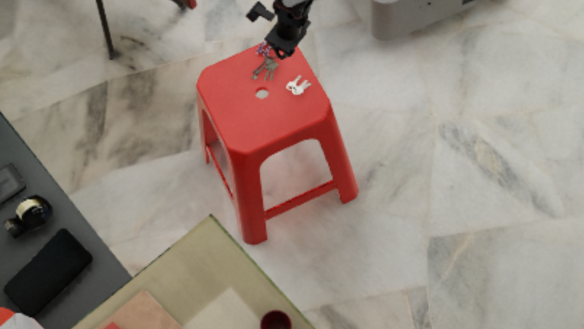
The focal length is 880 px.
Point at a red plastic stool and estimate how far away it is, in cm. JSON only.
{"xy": [240, 139], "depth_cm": 213.6}
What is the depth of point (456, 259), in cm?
235.6
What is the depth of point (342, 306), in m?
2.34
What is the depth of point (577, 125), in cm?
250.0
